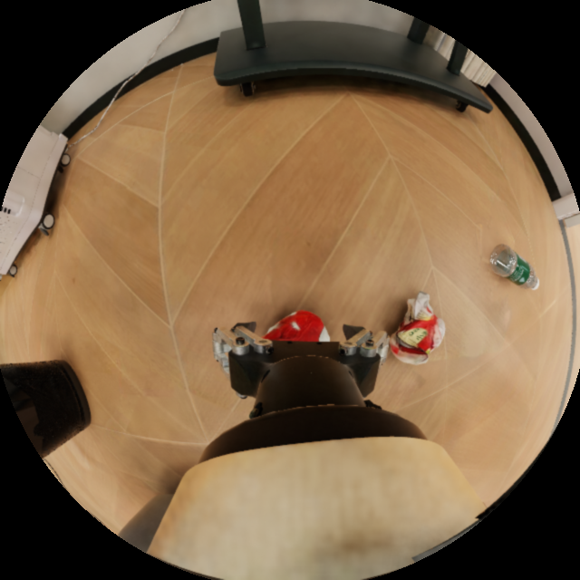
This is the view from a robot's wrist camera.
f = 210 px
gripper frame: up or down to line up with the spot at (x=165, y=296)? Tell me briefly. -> It's up in the gripper's frame.
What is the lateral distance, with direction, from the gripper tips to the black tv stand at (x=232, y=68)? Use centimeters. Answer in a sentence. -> The side-to-side move that centers the gripper on the black tv stand at (x=232, y=68) is 11.2 centimeters left.
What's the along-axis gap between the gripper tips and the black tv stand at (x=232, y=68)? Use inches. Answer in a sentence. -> Only counting the approach direction, the black tv stand at (x=232, y=68) is forward of the fingertip plane by 0.7 inches.
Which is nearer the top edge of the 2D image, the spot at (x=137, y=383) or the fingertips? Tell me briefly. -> The fingertips are nearer the top of the 2D image than the spot at (x=137, y=383).
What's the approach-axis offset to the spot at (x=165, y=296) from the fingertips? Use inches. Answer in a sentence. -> For the fingertips to be even with the spot at (x=165, y=296), the arm must advance 1.4 inches.
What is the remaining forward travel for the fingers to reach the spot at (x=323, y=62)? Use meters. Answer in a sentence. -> To be level with the spot at (x=323, y=62), the gripper must still advance 0.020 meters.
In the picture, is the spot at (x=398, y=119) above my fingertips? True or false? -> True.
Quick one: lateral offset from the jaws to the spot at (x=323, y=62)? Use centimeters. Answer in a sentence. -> Compared with the fingertips, the spot at (x=323, y=62) sits off to the side by 4.8 centimeters right.
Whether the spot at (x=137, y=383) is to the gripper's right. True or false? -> false
